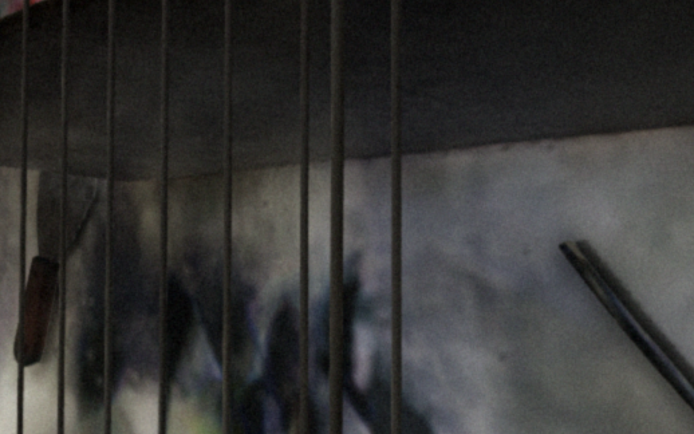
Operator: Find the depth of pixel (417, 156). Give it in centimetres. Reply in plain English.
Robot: From the viewpoint of this photo, pixel (417, 156) is 44.6 centimeters away.
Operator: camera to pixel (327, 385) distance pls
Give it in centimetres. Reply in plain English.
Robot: Pixel (327, 385) appears at a camera distance of 48.3 centimeters.
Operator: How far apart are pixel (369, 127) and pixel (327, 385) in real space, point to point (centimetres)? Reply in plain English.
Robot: Pixel (327, 385) lies at a distance from pixel (369, 127) of about 18.4 centimeters.
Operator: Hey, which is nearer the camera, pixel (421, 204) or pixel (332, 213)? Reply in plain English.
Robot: Between pixel (332, 213) and pixel (421, 204), the nearer to the camera turns out to be pixel (332, 213).
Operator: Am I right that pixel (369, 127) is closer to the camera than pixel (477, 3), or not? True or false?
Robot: false
